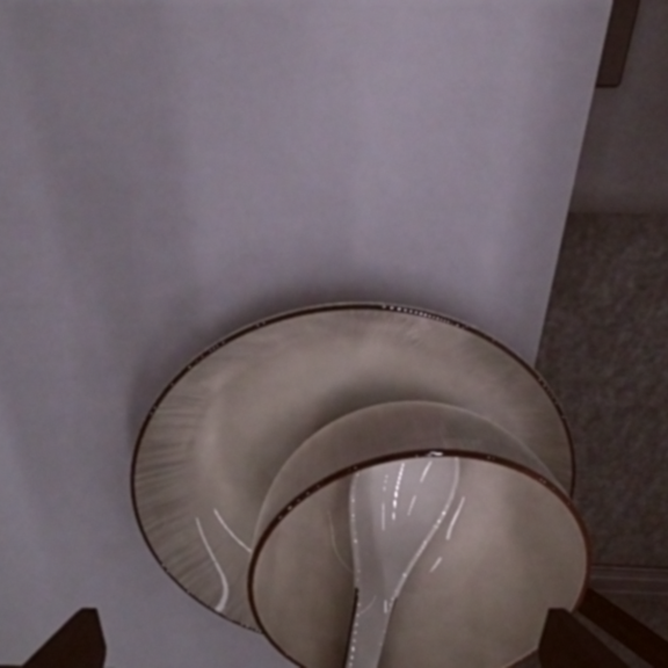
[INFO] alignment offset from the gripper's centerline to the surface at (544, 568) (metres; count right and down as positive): 0.086, 0.066
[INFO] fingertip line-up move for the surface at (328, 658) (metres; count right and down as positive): 0.005, 0.102
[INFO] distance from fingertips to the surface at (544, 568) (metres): 0.130
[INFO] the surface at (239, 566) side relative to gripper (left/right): left
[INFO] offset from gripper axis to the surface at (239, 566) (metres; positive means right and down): -0.036, 0.109
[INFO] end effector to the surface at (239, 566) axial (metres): 0.111
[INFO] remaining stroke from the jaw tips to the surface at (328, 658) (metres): 0.061
